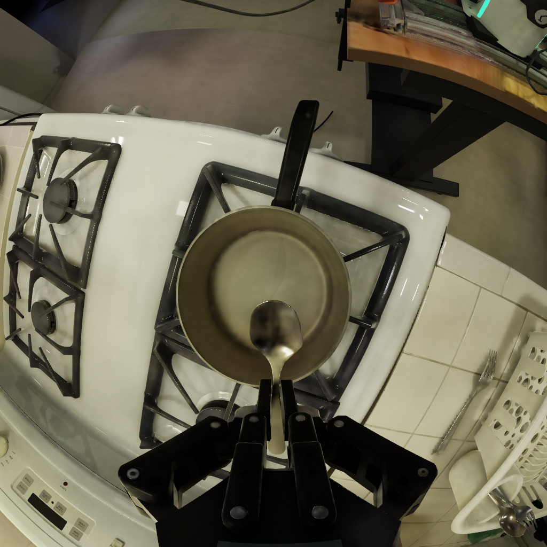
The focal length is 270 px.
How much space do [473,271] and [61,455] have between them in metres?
0.645

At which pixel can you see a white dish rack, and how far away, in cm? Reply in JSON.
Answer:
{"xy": [491, 473], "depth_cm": 19.4}

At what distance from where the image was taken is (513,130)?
99.6 centimetres

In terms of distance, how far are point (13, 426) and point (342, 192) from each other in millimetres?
620

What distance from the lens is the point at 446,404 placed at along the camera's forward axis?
0.286m

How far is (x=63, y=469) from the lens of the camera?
0.229 m

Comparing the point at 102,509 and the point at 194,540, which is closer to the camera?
the point at 194,540

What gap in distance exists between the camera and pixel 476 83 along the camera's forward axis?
0.923ft

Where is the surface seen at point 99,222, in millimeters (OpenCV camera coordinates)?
(-256, -75, 330)

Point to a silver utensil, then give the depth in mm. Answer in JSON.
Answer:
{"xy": [485, 383], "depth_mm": 263}

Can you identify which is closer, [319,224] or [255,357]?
[255,357]

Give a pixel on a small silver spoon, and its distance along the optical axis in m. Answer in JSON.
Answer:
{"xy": [270, 328], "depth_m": 0.150}

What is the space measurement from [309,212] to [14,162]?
623mm

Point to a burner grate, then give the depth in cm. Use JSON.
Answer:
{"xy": [338, 211], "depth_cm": 28.5}

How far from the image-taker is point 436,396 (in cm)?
28.8

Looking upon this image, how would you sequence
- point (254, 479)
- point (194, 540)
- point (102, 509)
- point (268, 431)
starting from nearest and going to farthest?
point (194, 540)
point (254, 479)
point (268, 431)
point (102, 509)

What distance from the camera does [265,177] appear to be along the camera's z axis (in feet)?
0.953

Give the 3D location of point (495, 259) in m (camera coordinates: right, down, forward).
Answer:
(0.292, -0.018, 0.265)

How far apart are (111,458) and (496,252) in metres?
1.725

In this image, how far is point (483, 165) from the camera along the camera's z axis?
1.054 meters

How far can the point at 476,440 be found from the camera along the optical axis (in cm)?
26.5
